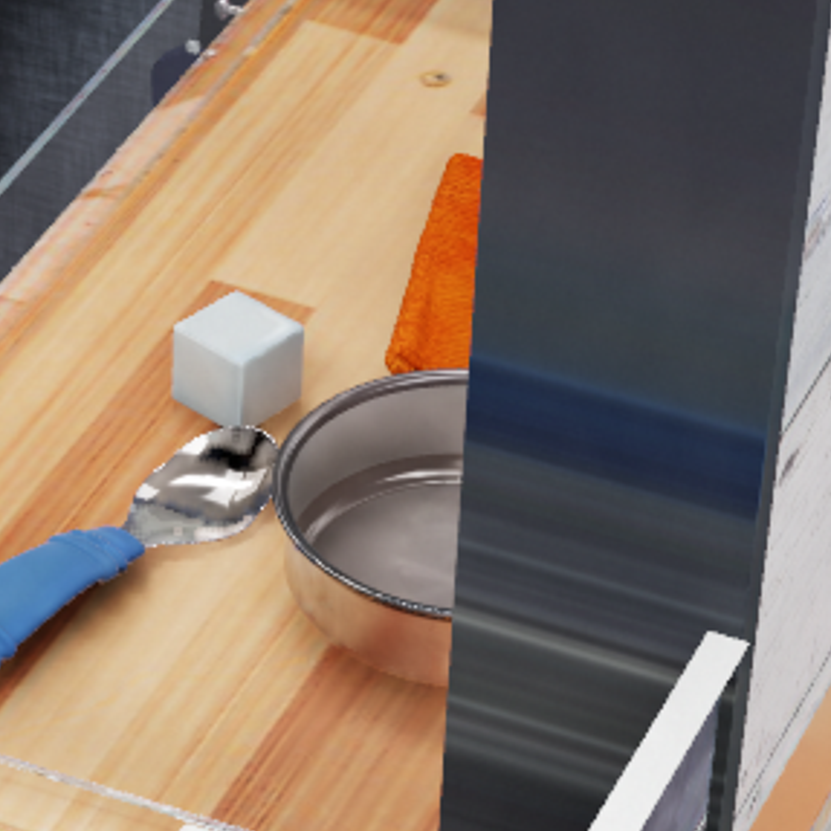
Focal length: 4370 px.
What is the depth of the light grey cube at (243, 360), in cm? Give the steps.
Real size ≈ 3.3 cm
Endpoints: (173, 360), (304, 360)
Size in the image = 304 − 173 = 131 px
Distance = focal length × real size / size in the image = 4370 × 3.3 / 131 = 110.1 cm
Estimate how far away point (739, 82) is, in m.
0.80
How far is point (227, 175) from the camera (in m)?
1.22
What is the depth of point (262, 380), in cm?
111.4
